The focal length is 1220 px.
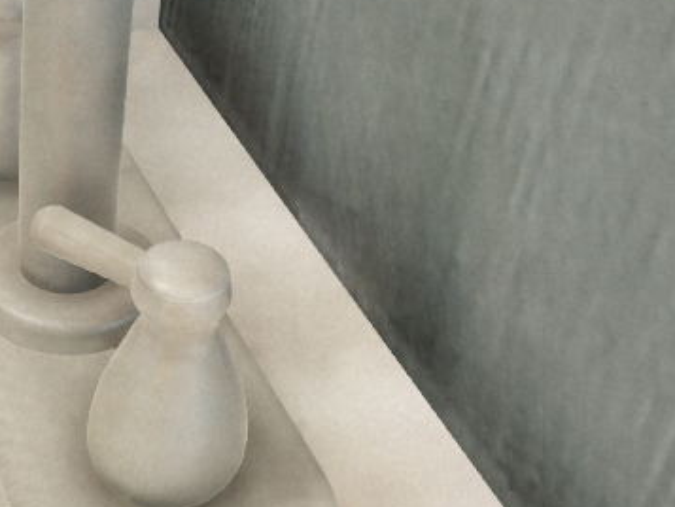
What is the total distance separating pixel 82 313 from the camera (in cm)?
23.9

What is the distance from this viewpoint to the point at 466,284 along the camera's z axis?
0.246 metres

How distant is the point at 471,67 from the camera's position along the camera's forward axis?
22.9 cm

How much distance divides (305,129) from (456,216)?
0.066m

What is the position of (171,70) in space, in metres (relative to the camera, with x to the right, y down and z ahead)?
(-0.048, -0.053, 0.352)

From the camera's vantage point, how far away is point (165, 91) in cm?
34.3

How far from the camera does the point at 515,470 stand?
243 mm

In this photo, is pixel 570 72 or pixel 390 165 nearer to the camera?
pixel 570 72

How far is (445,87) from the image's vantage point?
0.239 meters

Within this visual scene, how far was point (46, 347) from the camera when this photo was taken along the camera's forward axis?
23.8cm

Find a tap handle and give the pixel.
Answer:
[161,413]

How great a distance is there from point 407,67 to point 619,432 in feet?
0.282

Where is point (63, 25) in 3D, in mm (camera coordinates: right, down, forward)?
(-46, -39, 204)

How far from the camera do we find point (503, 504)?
0.249 m

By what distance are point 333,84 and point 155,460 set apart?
0.360 feet

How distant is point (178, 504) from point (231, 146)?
137 mm

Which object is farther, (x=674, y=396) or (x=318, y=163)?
(x=318, y=163)

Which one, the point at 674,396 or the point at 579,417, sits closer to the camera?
the point at 674,396
